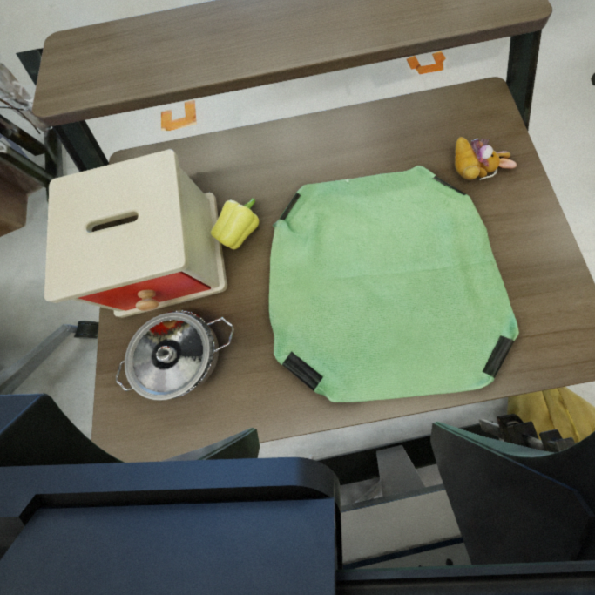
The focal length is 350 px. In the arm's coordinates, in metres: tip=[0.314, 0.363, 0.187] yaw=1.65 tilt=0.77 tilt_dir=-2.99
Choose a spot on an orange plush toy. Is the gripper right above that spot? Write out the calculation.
Orange plush toy: at (473, 165)
Spot straight below the gripper: (359, 400)
Error right in the image ≈ 0.166 m
Error up in the image ≈ 0.286 m
Image right, in the arm's axes = (cos(yaw), sin(yaw)) = (cos(1.65), sin(1.65)) = (-0.079, 0.997)
Image up, in the arm's axes = (-sin(yaw), cos(yaw)) = (-0.997, -0.079)
Move = error right · image right + error up · image up = 0.166 · (-0.079, 0.997) + 0.286 · (-0.997, -0.079) = (-0.298, 0.143) m
Goal = tip + move = (0.314, 0.363) + (-0.298, 0.143) = (0.016, 0.506) m
Distance to move = √((-0.298)² + 0.143²) = 0.331 m
Lined up (within 0.02 m)? 0.331 ≥ 0.02, so no
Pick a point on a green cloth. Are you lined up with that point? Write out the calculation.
Green cloth: at (429, 301)
Spot straight below the gripper: (359, 400)
Error right in the image ≈ 0.092 m
Error up in the image ≈ 0.111 m
Image right, in the arm's axes = (cos(yaw), sin(yaw)) = (cos(1.65), sin(1.65)) = (-0.079, 0.997)
Image up, in the arm's axes = (-sin(yaw), cos(yaw)) = (-0.997, -0.079)
Move = error right · image right + error up · image up = 0.092 · (-0.079, 0.997) + 0.111 · (-0.997, -0.079) = (-0.118, 0.083) m
Goal = tip + move = (0.314, 0.363) + (-0.118, 0.083) = (0.196, 0.446) m
Distance to move = √((-0.118)² + 0.083²) = 0.144 m
Lined up (within 0.02 m)? 0.144 ≥ 0.02, so no
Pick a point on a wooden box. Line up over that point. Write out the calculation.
Wooden box: at (99, 244)
Spot straight below the gripper: (359, 400)
Error right in the image ≈ -0.265 m
Error up in the image ≈ 0.167 m
Image right, in the arm's axes = (cos(yaw), sin(yaw)) = (cos(1.65), sin(1.65)) = (-0.079, 0.997)
Image up, in the arm's axes = (-sin(yaw), cos(yaw)) = (-0.997, -0.079)
Move = error right · image right + error up · image up = -0.265 · (-0.079, 0.997) + 0.167 · (-0.997, -0.079) = (-0.146, -0.277) m
Goal = tip + move = (0.314, 0.363) + (-0.146, -0.277) = (0.168, 0.086) m
Distance to move = √((-0.146)² + (-0.277)²) = 0.313 m
Already lined up (within 0.02 m)? 0.313 ≥ 0.02, so no
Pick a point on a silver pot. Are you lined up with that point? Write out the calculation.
Silver pot: at (207, 370)
Spot straight below the gripper: (359, 400)
Error right in the image ≈ -0.170 m
Error up in the image ≈ 0.039 m
Image right, in the arm's axes = (cos(yaw), sin(yaw)) = (cos(1.65), sin(1.65)) = (-0.079, 0.997)
Image up, in the arm's axes = (-sin(yaw), cos(yaw)) = (-0.997, -0.079)
Move = error right · image right + error up · image up = -0.170 · (-0.079, 0.997) + 0.039 · (-0.997, -0.079) = (-0.025, -0.173) m
Goal = tip + move = (0.314, 0.363) + (-0.025, -0.173) = (0.289, 0.190) m
Distance to move = √((-0.025)² + (-0.173)²) = 0.175 m
Lined up (within 0.02 m)? 0.175 ≥ 0.02, so no
